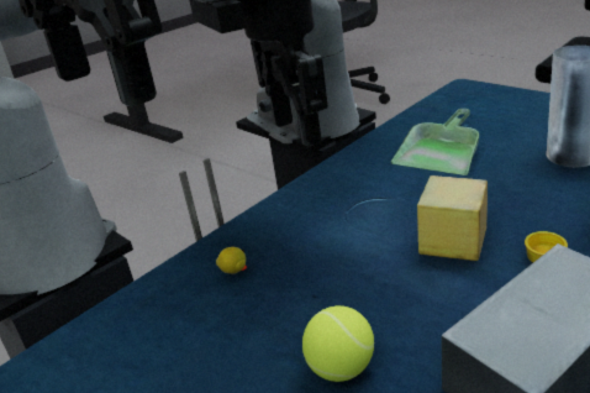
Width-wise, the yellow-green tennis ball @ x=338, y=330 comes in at 64 mm.
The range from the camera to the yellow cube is 661 mm.
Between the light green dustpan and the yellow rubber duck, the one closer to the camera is the yellow rubber duck.
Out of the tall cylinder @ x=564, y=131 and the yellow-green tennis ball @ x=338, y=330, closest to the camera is the yellow-green tennis ball.
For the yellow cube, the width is 86 mm.
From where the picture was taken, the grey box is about 522 mm away.
